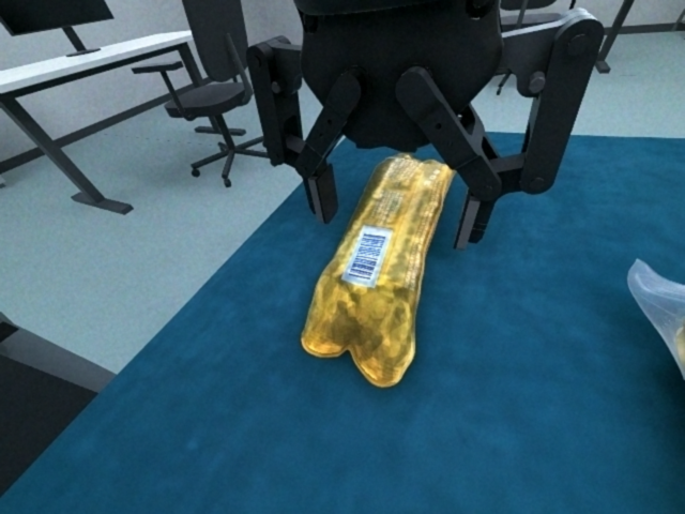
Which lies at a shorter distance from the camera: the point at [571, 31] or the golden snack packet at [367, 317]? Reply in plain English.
Of the two, the point at [571, 31] and the golden snack packet at [367, 317], the one nearest the camera is the point at [571, 31].
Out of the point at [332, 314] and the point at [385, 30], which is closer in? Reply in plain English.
Measured from the camera, the closer of the point at [332, 314] and the point at [385, 30] is the point at [385, 30].
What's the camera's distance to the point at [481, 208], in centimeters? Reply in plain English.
The distance between the camera and the point at [481, 208] comes out to 13.7 cm.
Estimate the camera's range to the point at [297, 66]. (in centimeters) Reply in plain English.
The scene depth at the point at [297, 66] is 12.6 cm.
